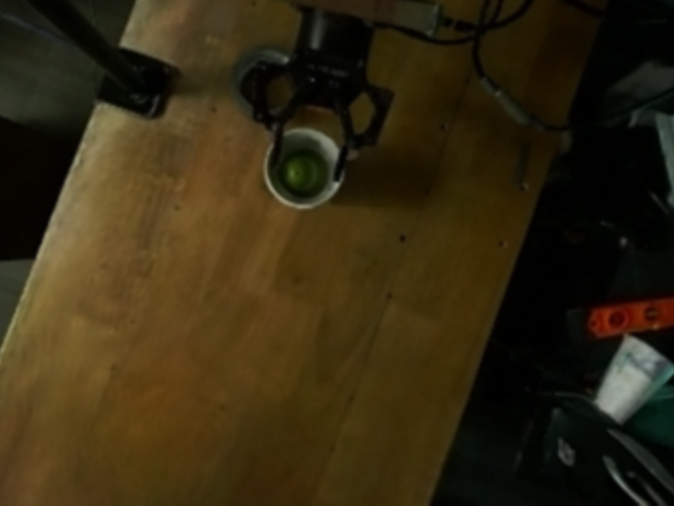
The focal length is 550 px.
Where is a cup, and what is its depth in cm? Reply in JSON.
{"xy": [632, 373], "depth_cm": 75.0}
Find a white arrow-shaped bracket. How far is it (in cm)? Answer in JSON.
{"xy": [668, 136], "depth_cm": 83.3}
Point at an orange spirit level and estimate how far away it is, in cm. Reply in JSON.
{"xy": [638, 314], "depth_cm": 79.6}
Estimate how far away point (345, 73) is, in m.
0.54
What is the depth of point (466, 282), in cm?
73.1
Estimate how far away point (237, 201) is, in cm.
73.3
